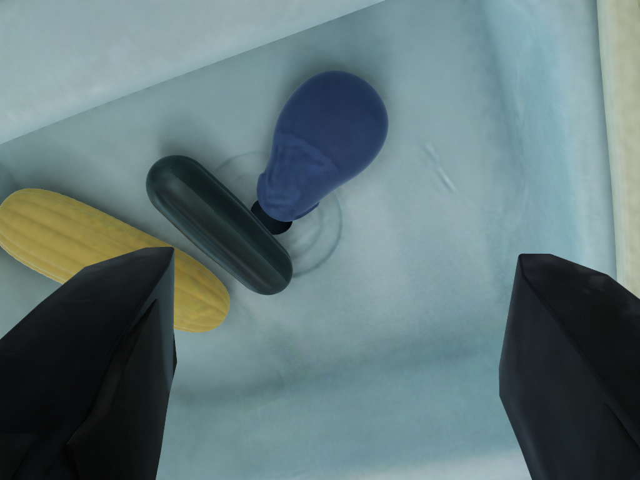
(1) How far left or right of the fingertips is the dark green cucumber? Answer in cm.
Solution: left 4.9 cm
(2) Where's the spot at (172, 67) relative to you, gripper frame, all three ways? Answer in cm.
Solution: left 4.1 cm, up 2.2 cm, forward 7.1 cm
(3) Gripper aimed at the spot at (192, 184), within 2 cm?
Solution: no
(4) How far must the arm move sideways so the gripper is aligned with the spot at (483, 267)? Answer in cm.
Solution: right 6.3 cm
